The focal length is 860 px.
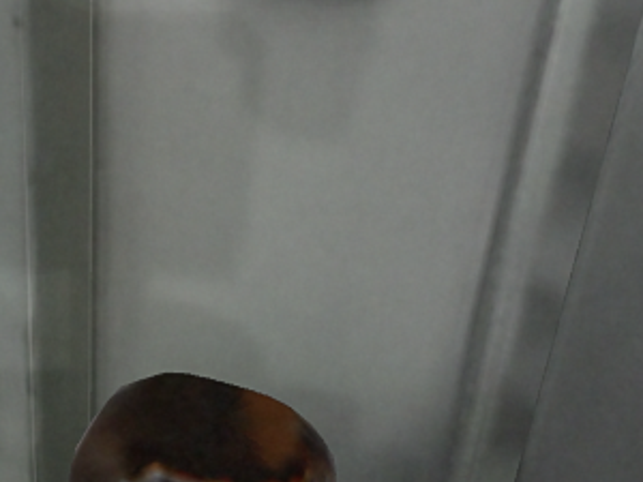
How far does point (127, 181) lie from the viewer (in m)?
0.158

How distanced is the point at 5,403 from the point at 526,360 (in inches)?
3.79

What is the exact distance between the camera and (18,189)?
14.2 cm

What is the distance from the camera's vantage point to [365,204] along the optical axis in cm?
14.4

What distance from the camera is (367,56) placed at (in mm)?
135

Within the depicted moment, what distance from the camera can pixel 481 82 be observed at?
0.429 feet

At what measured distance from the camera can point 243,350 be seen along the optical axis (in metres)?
0.162

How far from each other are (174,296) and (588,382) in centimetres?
7.8

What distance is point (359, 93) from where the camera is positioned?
138 mm

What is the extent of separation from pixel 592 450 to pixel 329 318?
0.050 m

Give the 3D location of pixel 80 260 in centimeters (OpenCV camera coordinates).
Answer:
(-4.6, 0.4, 16.2)

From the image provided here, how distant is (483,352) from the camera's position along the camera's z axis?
0.145 metres

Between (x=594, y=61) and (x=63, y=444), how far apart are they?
12.2 centimetres

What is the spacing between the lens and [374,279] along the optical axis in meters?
0.148

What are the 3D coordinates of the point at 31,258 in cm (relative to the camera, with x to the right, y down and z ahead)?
(-5.1, 0.3, 14.7)

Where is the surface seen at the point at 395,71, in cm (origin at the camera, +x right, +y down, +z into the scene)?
(1.1, -2.6, 13.5)

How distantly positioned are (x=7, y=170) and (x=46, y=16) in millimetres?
26
